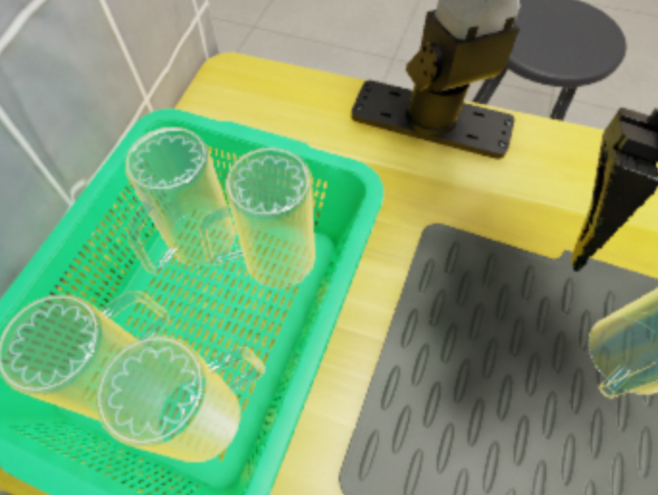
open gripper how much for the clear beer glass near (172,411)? 7.7 cm.
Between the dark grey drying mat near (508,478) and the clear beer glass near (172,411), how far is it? 29.3 cm.
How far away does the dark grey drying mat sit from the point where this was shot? 37.6 cm.
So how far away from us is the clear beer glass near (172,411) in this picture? 28.0 cm.
